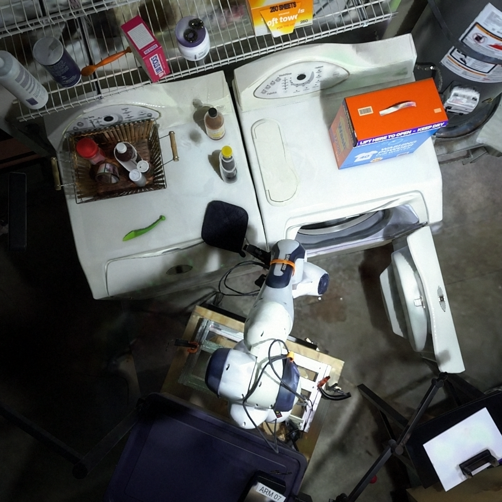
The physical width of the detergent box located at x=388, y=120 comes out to 0.40 m.
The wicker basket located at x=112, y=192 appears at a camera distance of 1.68 m.
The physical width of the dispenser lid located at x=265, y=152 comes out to 0.10 m.
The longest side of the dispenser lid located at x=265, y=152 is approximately 0.30 m.
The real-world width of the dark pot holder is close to 0.16 m.
